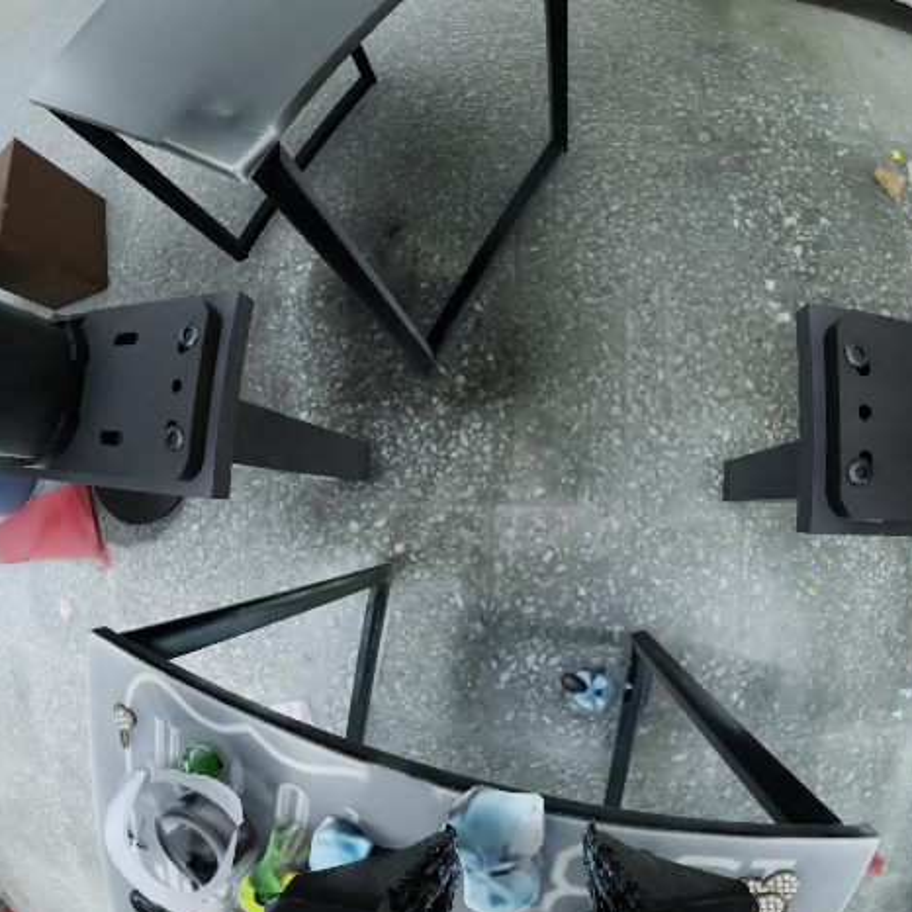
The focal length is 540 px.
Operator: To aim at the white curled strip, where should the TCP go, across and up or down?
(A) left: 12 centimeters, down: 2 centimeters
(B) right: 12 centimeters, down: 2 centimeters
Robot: (A)
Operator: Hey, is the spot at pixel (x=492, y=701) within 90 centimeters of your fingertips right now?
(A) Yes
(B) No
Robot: (A)
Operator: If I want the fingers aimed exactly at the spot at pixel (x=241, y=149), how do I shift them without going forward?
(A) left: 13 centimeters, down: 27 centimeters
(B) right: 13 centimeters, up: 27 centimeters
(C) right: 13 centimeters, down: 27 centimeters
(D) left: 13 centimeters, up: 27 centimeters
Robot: (D)
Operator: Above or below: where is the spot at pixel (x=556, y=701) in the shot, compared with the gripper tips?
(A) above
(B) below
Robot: (A)
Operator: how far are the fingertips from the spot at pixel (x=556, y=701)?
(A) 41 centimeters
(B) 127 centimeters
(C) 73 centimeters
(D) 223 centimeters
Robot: (A)
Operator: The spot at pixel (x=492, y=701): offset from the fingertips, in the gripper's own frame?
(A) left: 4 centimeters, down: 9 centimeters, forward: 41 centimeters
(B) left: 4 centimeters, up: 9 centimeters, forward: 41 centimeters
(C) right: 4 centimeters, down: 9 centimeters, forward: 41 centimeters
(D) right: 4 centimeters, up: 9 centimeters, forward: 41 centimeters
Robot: (A)
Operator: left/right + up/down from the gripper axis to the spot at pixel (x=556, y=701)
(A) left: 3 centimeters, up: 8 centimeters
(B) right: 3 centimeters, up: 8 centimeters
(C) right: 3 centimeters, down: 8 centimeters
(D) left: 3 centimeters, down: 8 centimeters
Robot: (C)
